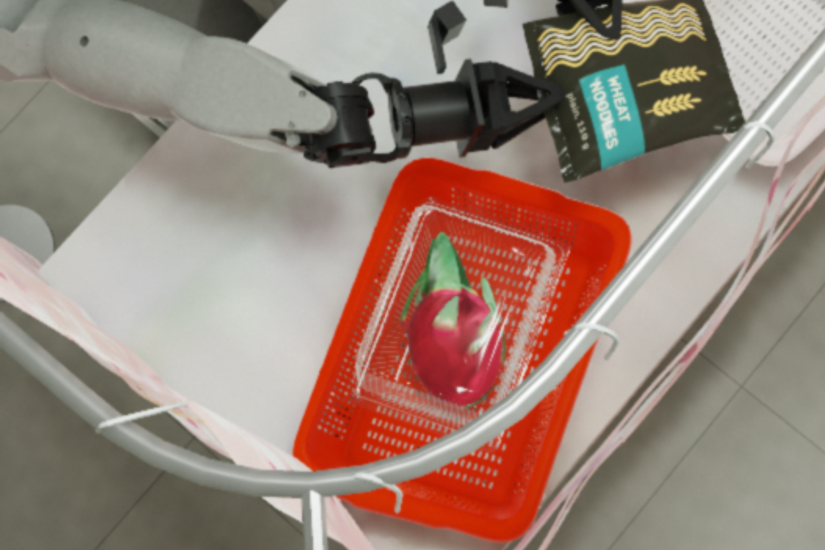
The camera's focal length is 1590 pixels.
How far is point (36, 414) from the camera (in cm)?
249.7
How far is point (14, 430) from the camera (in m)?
2.493
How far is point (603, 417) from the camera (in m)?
1.684
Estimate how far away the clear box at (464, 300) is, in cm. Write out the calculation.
Physical size ≈ 23.6 cm
Opposite edges: (418, 427), (495, 216)
Size in pixels = √((495 - 418)² + (427 - 216)²) = 225 px
Depth = focal length × physical size / size in pixels = 1590 × 23.6 / 225 = 166.8 cm
